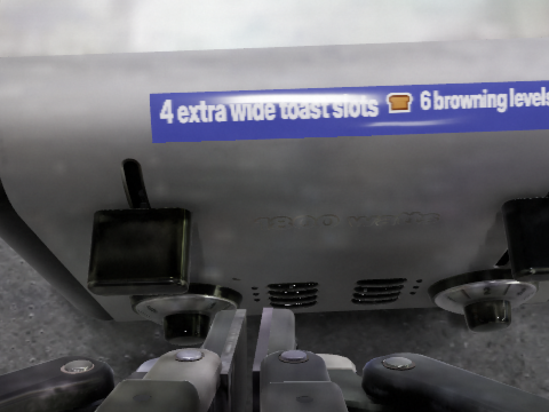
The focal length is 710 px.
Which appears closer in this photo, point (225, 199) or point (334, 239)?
point (225, 199)

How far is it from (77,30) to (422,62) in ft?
0.357

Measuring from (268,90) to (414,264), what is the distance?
118 mm

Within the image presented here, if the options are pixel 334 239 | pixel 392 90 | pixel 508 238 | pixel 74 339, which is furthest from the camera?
pixel 74 339

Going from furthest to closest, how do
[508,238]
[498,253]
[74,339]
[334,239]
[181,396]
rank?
1. [74,339]
2. [498,253]
3. [334,239]
4. [508,238]
5. [181,396]

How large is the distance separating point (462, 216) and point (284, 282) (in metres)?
0.094

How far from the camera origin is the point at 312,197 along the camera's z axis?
0.233 meters

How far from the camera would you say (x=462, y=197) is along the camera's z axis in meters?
0.235

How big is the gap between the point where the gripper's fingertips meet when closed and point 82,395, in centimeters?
6.3

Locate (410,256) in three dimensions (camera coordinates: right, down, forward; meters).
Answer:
(0.055, 0.021, 0.287)

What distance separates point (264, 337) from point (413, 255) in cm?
15.1

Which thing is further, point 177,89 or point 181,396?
point 177,89

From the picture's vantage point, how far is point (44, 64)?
0.720 ft

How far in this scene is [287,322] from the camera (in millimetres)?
158

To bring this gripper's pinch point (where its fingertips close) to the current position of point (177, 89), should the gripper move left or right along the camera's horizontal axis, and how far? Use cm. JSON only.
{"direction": "left", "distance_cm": 2.5}

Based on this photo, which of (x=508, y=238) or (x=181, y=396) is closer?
(x=181, y=396)

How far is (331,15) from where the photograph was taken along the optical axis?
0.734 ft

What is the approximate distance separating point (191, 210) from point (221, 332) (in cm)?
9.2

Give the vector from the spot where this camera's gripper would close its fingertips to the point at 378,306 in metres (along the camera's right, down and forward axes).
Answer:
(0.057, 0.015, 0.185)

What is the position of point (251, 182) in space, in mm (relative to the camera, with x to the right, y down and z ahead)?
(-8, -8, 227)

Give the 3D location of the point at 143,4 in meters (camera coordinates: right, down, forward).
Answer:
(-0.042, -0.065, 0.228)

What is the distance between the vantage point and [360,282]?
317 mm

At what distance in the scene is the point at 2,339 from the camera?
376 mm

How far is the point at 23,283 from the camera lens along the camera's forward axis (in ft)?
1.274

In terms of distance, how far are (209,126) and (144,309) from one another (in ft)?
0.434

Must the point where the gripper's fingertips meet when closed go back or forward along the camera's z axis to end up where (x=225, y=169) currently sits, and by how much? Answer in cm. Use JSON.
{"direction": "forward", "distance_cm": 5.0}

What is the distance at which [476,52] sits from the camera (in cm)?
21.7
